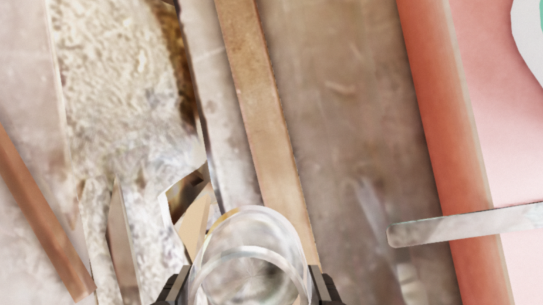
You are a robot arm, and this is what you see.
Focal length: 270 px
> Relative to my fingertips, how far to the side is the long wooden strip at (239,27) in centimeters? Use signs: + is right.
-1.6
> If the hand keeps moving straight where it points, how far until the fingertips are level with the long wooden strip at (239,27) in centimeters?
10.7
